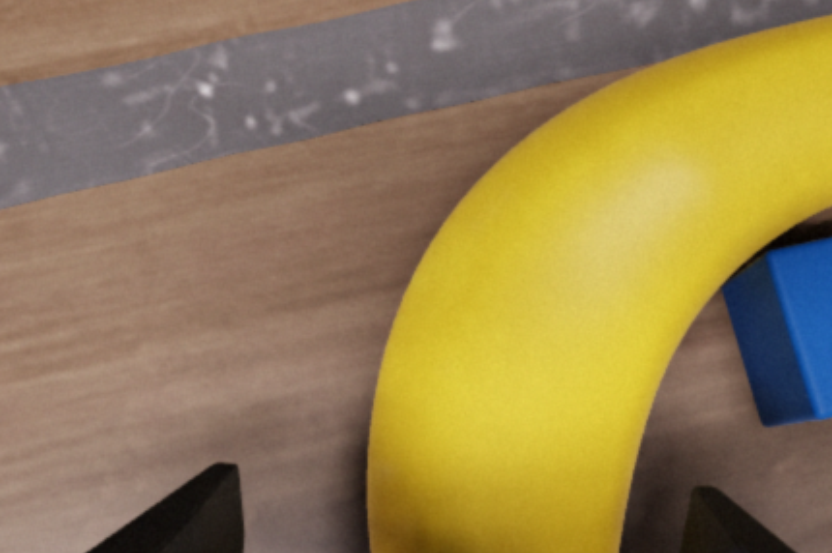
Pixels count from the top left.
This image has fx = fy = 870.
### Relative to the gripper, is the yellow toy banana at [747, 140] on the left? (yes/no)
No.

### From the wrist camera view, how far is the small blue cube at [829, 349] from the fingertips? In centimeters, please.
5.7

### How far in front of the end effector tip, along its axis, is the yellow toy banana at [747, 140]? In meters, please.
0.029

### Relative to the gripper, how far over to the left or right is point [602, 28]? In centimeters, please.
2.4 right

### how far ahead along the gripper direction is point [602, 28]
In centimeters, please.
8.0

